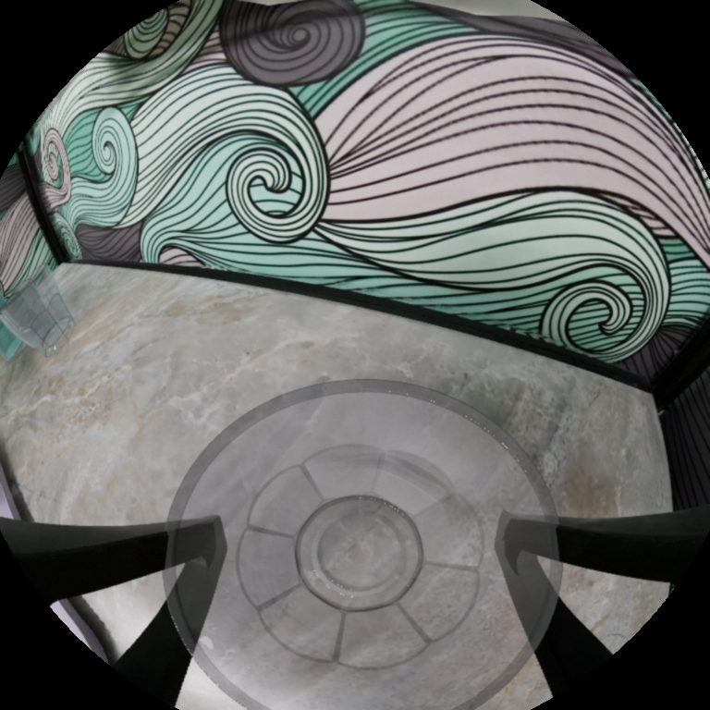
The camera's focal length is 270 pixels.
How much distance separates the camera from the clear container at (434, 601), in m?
It's roughly 0.063 m from the lens.
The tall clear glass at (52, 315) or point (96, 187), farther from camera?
Point (96, 187) sits farther back.
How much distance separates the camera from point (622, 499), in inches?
It's 4.1 in away.
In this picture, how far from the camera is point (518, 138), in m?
Depth: 0.119 m.
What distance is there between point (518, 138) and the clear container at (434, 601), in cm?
Somewhere around 25.1 cm.
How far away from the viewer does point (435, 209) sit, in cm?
Somewhere near 18.3 cm.
